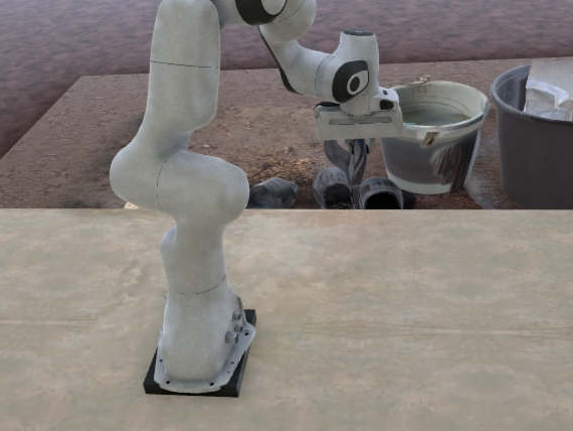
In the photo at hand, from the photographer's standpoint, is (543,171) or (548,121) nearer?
(548,121)

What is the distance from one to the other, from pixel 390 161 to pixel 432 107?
26.5 cm

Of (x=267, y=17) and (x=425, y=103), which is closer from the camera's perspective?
(x=267, y=17)

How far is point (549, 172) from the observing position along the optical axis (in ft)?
5.627

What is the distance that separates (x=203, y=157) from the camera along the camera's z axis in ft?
3.525

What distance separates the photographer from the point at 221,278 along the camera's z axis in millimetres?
1201

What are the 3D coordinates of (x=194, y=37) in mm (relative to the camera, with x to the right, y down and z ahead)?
(-139, -267, 1017)

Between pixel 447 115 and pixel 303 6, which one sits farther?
pixel 447 115

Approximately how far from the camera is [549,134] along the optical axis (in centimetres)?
164.8

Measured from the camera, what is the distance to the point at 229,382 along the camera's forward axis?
3.875 ft

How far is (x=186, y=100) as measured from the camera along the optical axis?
103.5 centimetres

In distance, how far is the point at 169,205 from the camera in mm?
1077

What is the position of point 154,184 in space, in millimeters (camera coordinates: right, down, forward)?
(-211, -49, 1076)

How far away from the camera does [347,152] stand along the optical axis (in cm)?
173.9

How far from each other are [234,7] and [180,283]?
0.469m

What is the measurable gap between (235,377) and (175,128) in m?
0.449

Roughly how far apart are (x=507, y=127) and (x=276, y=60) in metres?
0.683
